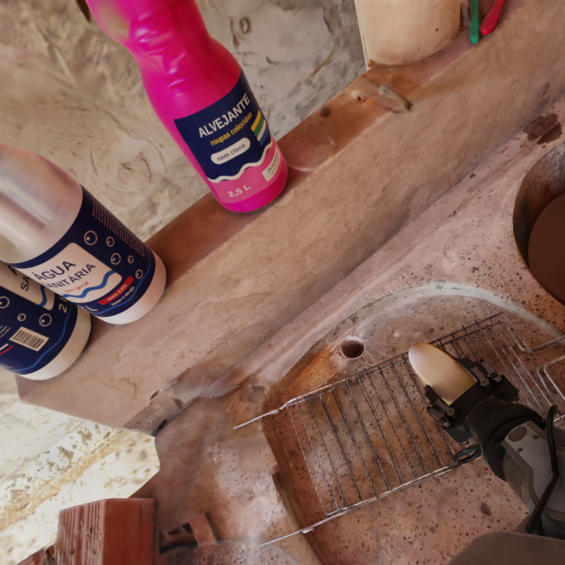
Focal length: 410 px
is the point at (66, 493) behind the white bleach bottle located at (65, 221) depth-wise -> yes
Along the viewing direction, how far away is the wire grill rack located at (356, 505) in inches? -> approx. 22.6in
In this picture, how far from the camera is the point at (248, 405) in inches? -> approx. 27.9in
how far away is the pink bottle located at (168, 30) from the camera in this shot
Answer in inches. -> approx. 13.9in
